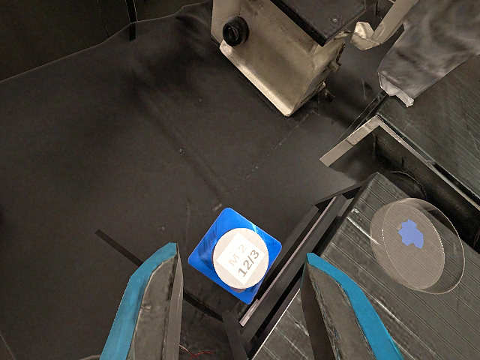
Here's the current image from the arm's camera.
Operator: Which direction and how far sideways to align the fingertips with pixel (109, 312)?
Robot: 7 in to the left
Operator: Relative to the gripper's current aim, how far over and up or down is pixel (7, 352)?
Robot: 12 in to the left and 10 in down
Operator: Would moving the gripper 5 in in its pointing direction leave it still before the clear petri dish at pixel (400, 228)? Yes or no?
Robot: no
